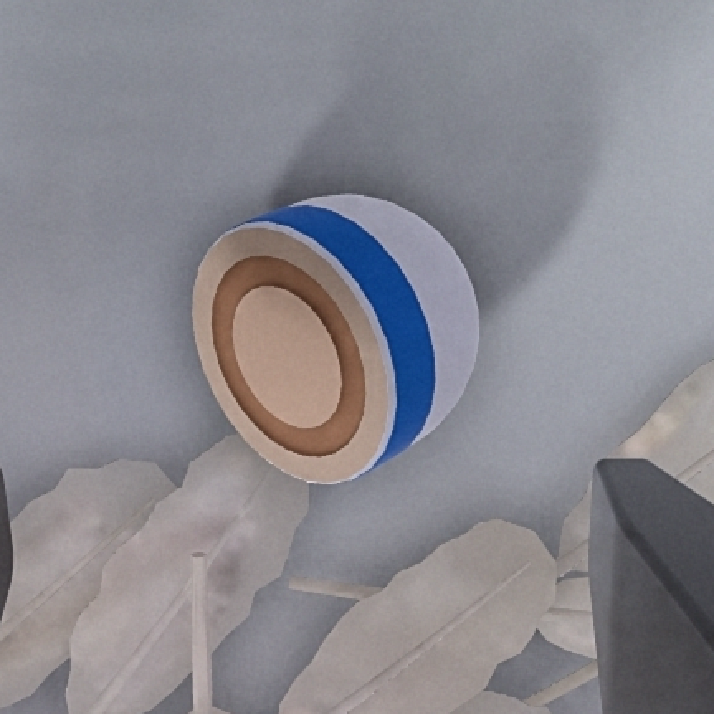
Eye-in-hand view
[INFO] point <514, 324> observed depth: 16.2 cm
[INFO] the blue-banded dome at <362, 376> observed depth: 13.3 cm
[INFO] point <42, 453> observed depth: 15.8 cm
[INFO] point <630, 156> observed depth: 15.8 cm
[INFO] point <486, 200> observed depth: 15.7 cm
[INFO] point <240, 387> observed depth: 14.6 cm
